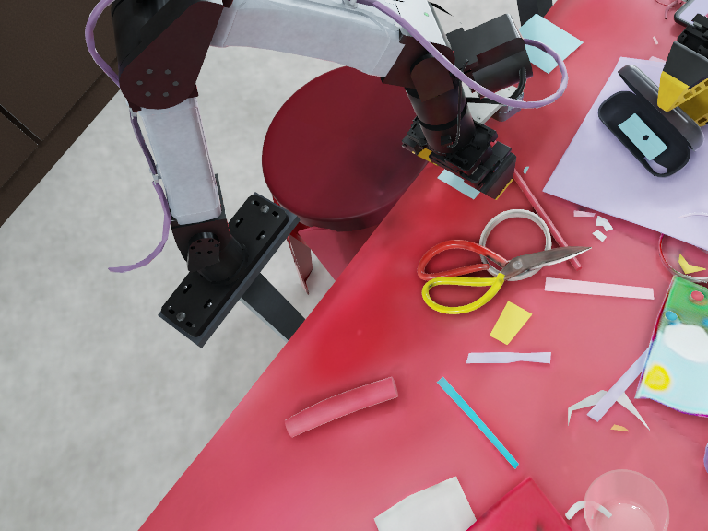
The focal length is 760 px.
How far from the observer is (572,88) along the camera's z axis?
97.6 centimetres

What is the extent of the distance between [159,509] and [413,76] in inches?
22.65

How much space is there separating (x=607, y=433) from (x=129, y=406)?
133.1 cm

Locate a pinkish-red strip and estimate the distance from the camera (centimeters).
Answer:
(351, 403), 86.0 centimeters

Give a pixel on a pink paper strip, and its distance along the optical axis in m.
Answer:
(638,290), 0.834 m

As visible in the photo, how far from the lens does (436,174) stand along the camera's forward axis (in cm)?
98.2

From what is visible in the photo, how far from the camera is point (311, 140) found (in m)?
1.386

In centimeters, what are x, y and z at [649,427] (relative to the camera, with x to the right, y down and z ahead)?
(29.9, 16.4, 77.2)

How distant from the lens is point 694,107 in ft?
2.862

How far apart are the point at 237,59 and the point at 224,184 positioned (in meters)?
0.435

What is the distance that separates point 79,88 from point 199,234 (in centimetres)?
155.3

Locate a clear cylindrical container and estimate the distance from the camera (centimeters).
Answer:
(638,501), 73.7 centimeters

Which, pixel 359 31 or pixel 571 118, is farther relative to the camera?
pixel 571 118

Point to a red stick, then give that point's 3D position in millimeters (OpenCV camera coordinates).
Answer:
(544, 218), at (225, -56, 899)

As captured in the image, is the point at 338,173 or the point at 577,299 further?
the point at 338,173

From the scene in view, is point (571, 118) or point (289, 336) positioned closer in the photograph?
point (571, 118)

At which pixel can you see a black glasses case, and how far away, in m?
[622, 103], 0.930 m

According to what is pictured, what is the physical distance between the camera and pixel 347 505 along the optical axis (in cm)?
83.1

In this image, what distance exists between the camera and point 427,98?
0.758 meters

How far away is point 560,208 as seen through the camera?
907mm

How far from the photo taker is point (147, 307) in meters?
1.945

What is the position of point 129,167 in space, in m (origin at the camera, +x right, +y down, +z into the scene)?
(-0.643, -0.281, 2.182)

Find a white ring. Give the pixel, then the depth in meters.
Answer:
[501,217], 0.915 meters
